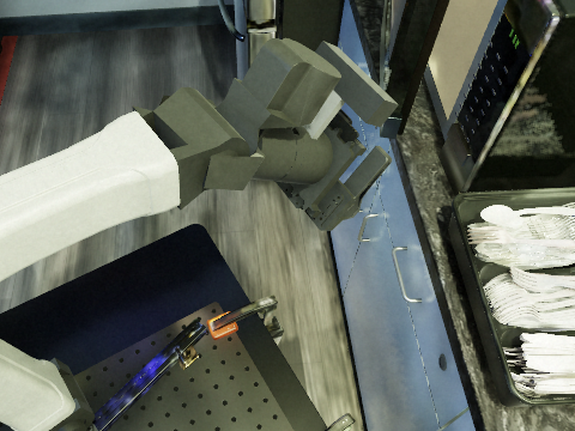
range to point [221, 86]: 2.1 metres.
point [374, 325] range from camera: 1.2 metres.
3D dist point [483, 83] to point [325, 295]: 1.0 metres.
distance from the white fork located at [542, 242] to point [374, 325]: 0.5 metres.
the white fork located at [542, 242] camera depth: 0.8 metres.
point [325, 295] observed depth: 1.6 metres.
estimated depth of point [177, 235]: 0.9 metres.
depth at point [483, 83]: 0.8 metres.
